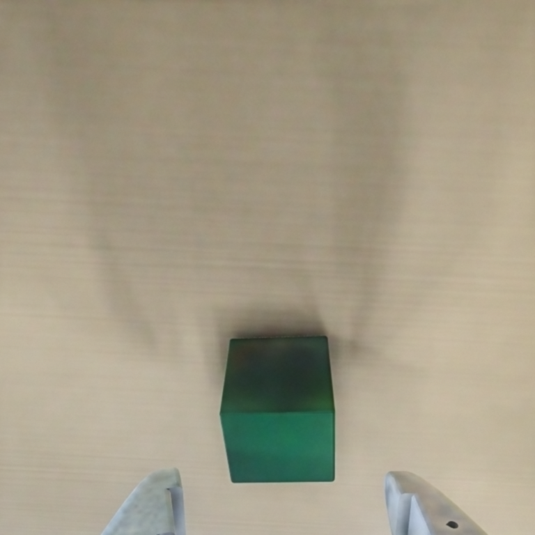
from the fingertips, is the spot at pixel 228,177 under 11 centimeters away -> yes
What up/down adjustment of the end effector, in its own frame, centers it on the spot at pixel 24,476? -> down: 3.1 centimeters
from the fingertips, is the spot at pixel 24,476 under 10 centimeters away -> yes
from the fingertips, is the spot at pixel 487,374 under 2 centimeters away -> no
